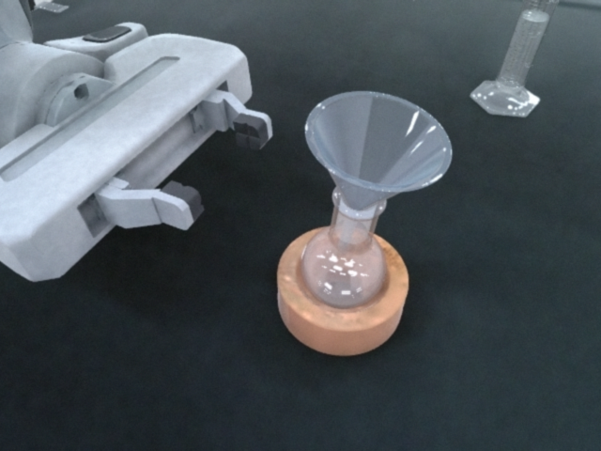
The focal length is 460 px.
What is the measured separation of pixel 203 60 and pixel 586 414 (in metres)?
0.311

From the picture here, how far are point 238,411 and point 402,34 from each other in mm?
482

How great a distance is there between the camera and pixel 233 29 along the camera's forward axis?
0.575 meters

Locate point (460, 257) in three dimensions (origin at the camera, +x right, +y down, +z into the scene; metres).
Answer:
(0.112, 0.023, 0.329)

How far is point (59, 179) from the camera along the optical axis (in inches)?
8.95

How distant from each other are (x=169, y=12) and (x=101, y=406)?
528 mm

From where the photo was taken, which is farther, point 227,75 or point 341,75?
point 341,75

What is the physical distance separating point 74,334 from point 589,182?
40.1 cm

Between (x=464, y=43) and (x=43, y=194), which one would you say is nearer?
(x=43, y=194)

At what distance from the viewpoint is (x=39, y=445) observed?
240 millimetres

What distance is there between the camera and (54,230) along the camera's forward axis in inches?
8.47

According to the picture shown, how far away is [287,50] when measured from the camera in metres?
0.538

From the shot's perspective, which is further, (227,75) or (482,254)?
(482,254)

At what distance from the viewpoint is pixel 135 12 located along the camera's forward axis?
61.1 cm

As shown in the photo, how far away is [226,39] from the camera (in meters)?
0.556

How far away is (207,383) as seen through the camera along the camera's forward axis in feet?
0.867

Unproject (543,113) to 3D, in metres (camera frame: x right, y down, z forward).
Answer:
(0.231, -0.107, 0.450)

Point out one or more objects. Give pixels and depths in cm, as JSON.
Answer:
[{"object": "clear funnel", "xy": [347, 140], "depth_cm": 22.8}, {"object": "clear graduated cylinder", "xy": [541, 13], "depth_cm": 38.9}, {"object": "clear round bottom flask", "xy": [337, 257], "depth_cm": 25.2}]
